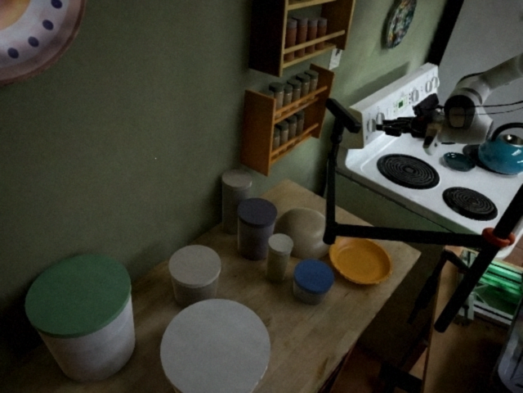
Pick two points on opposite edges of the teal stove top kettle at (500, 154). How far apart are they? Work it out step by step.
Physical size ≈ 18.6 cm
Edges: (500, 126), (500, 172)
Size in the image = 172 - 126 = 46 px
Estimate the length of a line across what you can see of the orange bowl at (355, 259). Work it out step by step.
Physical size ≈ 18.1 cm
Edges: (329, 258), (392, 263)
Size in the image = √((392 - 329)² + (263 - 258)²) = 63 px
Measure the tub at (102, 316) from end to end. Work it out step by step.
Physical size ≈ 25.6 cm
Edges: (56, 263), (124, 365)
Size in the image = √((124 - 56)² + (365 - 263)²) = 123 px
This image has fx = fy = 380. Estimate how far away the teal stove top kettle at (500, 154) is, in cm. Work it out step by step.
Distance from the camera = focal length × physical size / size in the image = 380 × 18.6 / 46 = 153.7 cm
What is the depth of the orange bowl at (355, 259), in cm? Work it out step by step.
Distance from the camera = focal length × physical size / size in the image = 380 × 18.1 / 63 = 109.2 cm
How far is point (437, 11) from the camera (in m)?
1.879
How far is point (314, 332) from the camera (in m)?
0.935
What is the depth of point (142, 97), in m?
0.753
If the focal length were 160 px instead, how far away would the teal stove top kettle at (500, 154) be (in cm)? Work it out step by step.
Distance from the camera = focal length × physical size / size in the image = 160 × 18.6 / 46 = 64.7 cm
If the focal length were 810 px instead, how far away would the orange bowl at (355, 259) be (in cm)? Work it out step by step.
Distance from the camera = focal length × physical size / size in the image = 810 × 18.1 / 63 = 232.7 cm
